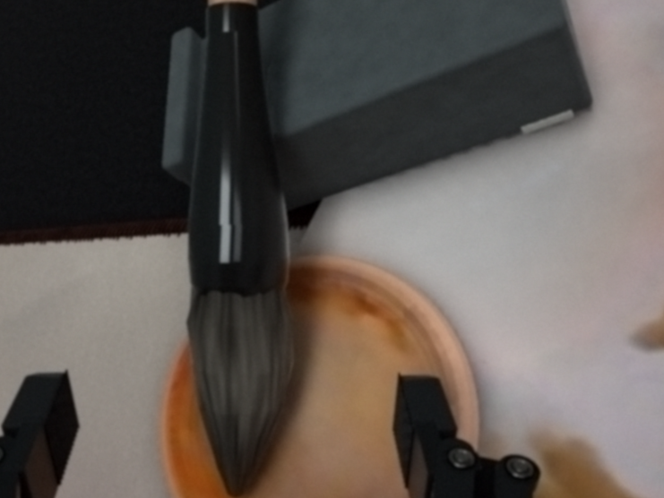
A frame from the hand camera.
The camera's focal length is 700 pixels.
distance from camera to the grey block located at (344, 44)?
roughly 21.1 cm
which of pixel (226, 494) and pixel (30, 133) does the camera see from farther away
pixel (30, 133)
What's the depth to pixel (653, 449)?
roughly 17.1 cm
